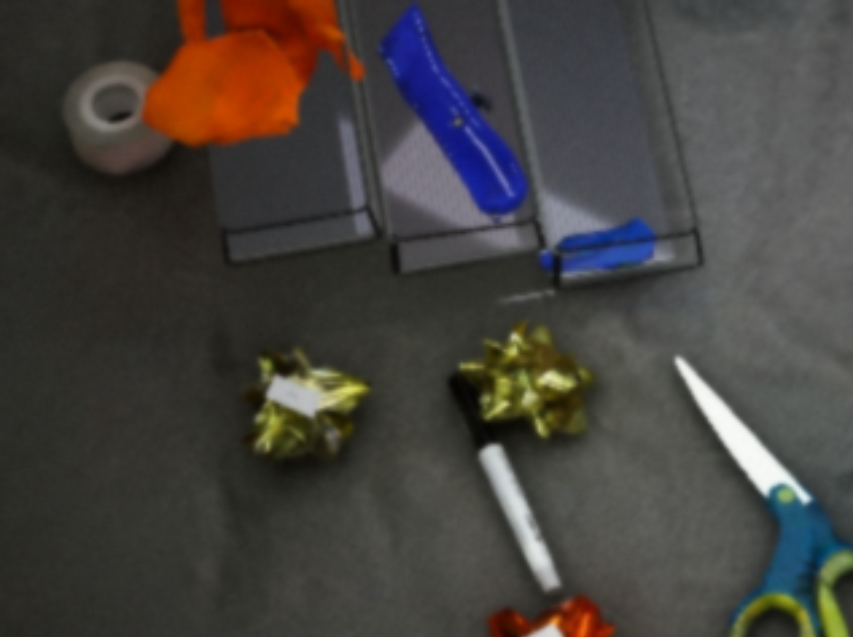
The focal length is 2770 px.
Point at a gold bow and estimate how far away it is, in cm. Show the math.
Position in the image: (297, 420)
Edges: (242, 384), (349, 440)
Size in the image = √((349 - 242)² + (440 - 384)²) = 121 px
Physical size ≈ 5.9 cm
Depth = focal length · physical size / size in the image = 2770 · 5.9 / 121 = 135.1 cm
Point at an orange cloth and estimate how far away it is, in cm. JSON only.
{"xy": [246, 81], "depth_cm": 134.0}
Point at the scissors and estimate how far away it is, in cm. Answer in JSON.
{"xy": [784, 498], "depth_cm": 132.7}
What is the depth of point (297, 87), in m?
1.348
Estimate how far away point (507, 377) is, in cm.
134.5
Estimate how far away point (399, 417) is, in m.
1.368
